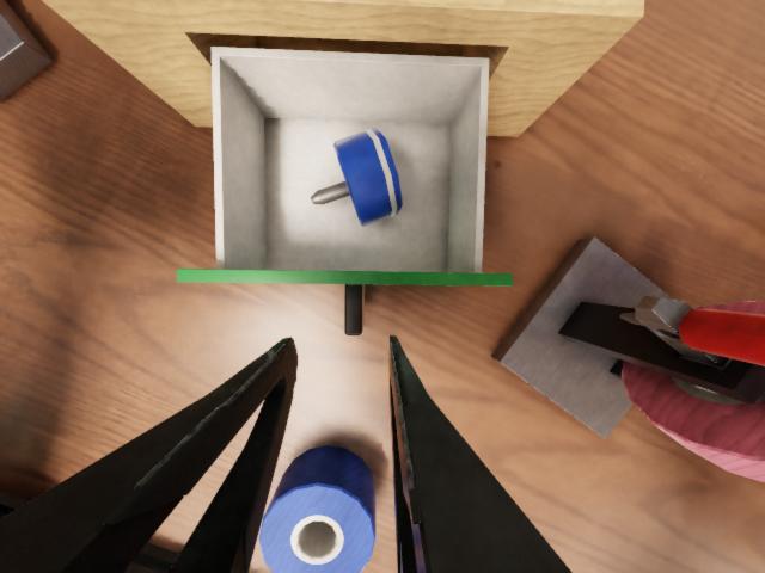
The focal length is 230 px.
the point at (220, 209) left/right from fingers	6.2cm to the left.
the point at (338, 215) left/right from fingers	1.3cm to the left.
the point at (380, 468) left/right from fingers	1.5cm to the right.
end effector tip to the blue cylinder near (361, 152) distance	9.3cm.
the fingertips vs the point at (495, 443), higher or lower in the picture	Higher.
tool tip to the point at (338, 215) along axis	9.5cm.
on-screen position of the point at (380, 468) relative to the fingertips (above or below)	Below.
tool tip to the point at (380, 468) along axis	0.8cm.
